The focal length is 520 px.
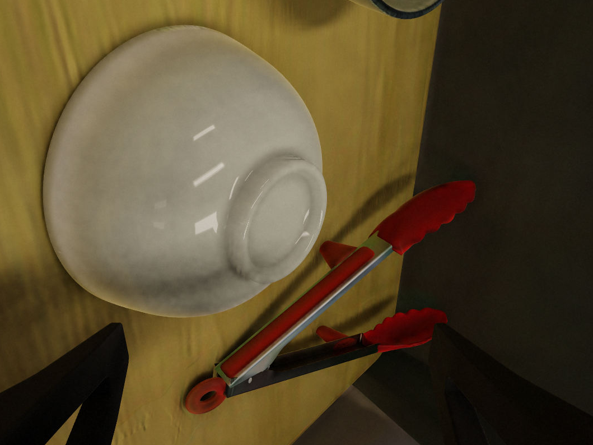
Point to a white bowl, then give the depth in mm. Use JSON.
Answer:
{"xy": [184, 230], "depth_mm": 177}

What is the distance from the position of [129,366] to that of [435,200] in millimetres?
226

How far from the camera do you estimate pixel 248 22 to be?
23.7 centimetres

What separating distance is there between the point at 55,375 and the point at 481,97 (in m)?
0.352

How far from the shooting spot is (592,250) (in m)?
0.342

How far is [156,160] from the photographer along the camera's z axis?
17.1 centimetres

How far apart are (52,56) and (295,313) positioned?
0.651ft

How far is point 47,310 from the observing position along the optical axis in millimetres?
205

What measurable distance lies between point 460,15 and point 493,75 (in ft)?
0.158

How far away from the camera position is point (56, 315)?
20.8 cm

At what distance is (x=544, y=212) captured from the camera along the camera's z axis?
366 mm

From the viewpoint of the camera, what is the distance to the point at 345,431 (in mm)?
445

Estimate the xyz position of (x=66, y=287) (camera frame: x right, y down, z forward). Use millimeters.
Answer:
(-94, 27, 208)

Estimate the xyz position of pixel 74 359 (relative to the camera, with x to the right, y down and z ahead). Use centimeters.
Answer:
(-5.0, 3.0, 11.3)

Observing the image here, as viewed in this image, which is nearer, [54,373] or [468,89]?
[54,373]

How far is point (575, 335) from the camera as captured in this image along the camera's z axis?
370 mm

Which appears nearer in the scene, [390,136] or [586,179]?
[586,179]

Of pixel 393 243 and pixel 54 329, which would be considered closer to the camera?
pixel 54 329
